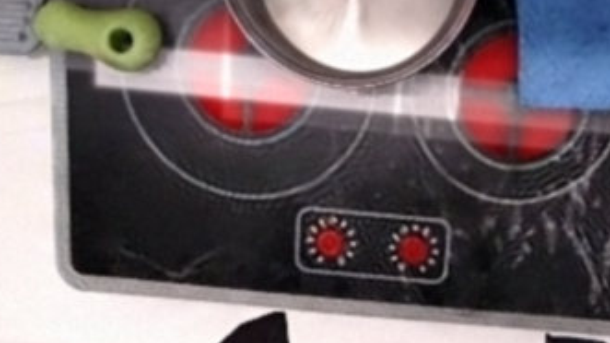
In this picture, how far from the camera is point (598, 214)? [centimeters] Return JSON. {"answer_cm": 25.1}
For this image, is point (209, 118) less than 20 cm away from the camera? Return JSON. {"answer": false}
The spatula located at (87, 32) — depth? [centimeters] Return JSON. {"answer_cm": 27.2}
